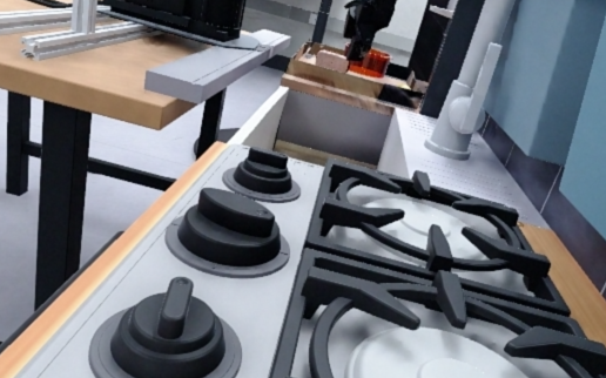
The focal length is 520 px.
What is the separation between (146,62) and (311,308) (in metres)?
0.532

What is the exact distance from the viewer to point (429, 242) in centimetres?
26.4

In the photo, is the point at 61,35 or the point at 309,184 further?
the point at 61,35

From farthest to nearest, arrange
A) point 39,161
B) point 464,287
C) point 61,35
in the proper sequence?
point 39,161 > point 61,35 > point 464,287

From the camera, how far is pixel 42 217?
1.926 feet

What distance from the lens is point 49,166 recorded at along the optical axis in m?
0.563

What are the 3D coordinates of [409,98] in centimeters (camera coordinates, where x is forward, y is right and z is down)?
(72.7, 15.0, -12.8)

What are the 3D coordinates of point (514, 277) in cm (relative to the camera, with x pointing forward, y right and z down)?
(28.7, 11.9, 5.0)

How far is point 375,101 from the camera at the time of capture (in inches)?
28.06

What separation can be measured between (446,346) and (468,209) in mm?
139

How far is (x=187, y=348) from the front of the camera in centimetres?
16.1

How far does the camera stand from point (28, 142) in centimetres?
127.1

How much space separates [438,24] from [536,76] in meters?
0.598

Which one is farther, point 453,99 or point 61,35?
point 61,35

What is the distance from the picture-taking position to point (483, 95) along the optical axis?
48.0 cm

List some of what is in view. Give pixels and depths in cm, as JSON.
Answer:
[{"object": "knob", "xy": [176, 337], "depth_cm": 16.1}, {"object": "tap lever", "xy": [466, 119], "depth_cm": 49.0}]

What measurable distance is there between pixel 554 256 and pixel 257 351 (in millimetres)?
261

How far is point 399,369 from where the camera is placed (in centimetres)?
18.4
